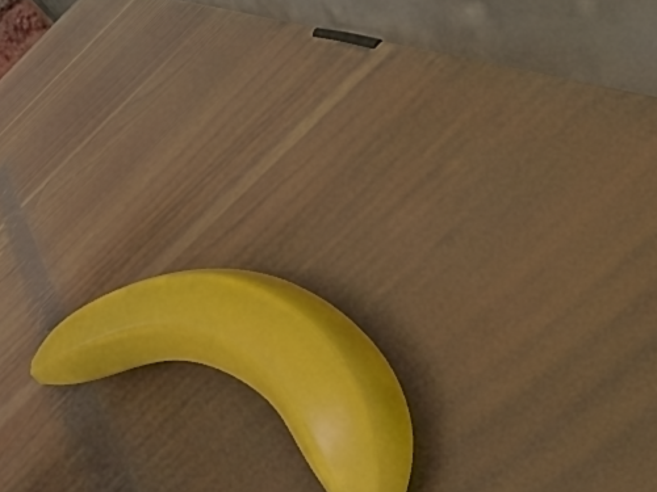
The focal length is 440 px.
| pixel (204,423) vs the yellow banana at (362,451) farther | pixel (204,423) |
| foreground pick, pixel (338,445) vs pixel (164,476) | pixel (338,445) |
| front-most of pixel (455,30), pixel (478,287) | pixel (478,287) |
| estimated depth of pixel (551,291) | 14.6 cm |
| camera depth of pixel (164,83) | 30.8 cm |
